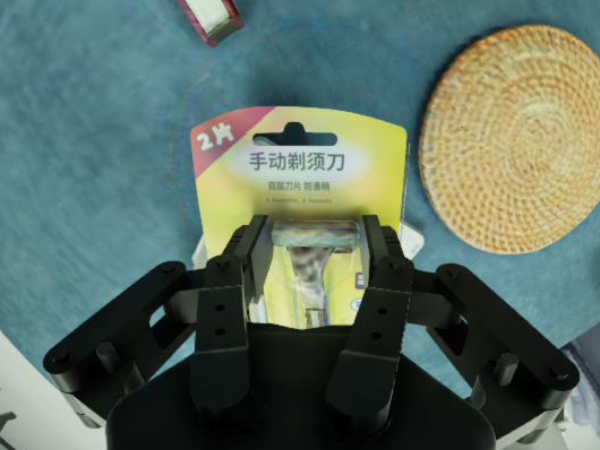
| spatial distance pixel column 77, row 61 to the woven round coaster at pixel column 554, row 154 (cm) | 33.1 |
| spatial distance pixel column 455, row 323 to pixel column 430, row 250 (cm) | 13.5 |
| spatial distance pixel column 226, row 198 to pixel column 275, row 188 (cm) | 2.4 |
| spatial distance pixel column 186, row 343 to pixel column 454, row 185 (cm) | 25.7 |
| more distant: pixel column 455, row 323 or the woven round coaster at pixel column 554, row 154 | woven round coaster at pixel column 554, row 154 |
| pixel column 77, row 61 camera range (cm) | 19.5 |
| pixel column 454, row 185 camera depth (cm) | 20.4 |
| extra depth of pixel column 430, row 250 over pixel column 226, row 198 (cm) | 7.4 |
